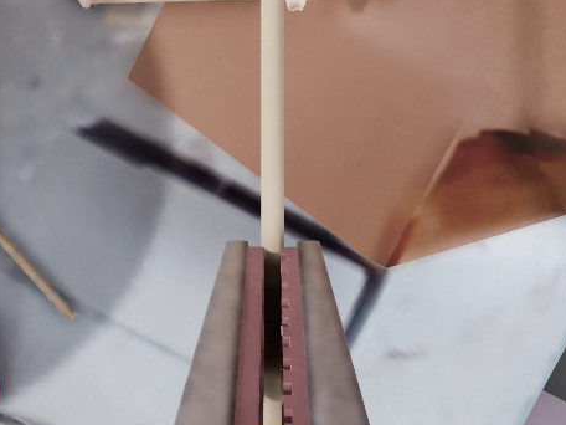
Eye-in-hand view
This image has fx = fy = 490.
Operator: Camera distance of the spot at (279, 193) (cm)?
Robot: Roughly 9.0 cm.
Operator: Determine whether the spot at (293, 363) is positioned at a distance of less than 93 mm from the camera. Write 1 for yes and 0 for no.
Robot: 1
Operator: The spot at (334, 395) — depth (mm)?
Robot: Estimated at 60 mm.
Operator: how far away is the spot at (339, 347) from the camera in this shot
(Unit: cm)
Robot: 6.7 cm.
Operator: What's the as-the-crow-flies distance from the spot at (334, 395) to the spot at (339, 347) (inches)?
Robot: About 0.3 in.
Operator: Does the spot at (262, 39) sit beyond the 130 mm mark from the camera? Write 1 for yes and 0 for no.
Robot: 0
